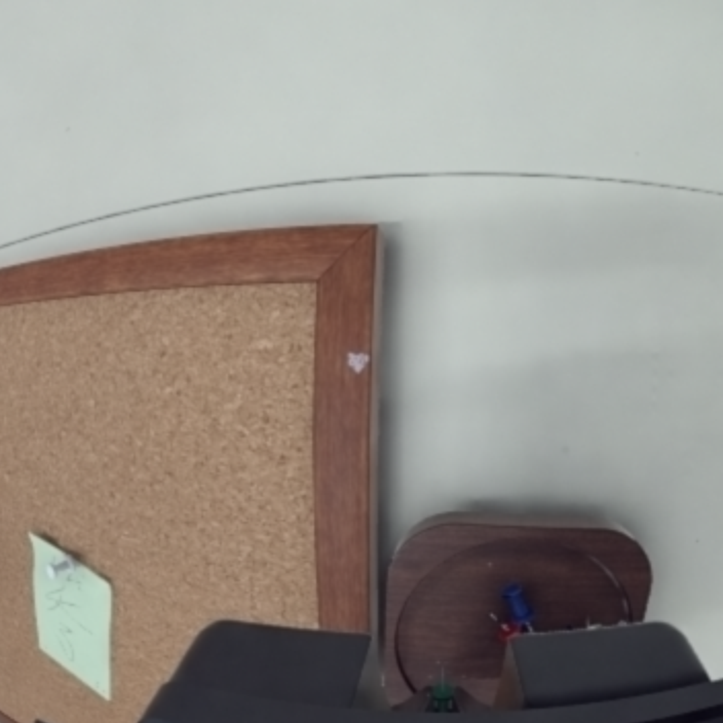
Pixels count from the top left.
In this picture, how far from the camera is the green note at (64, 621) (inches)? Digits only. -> 6.8
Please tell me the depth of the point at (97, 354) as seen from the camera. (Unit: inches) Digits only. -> 6.5
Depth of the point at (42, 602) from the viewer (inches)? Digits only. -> 6.9
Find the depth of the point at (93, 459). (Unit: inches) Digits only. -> 6.6
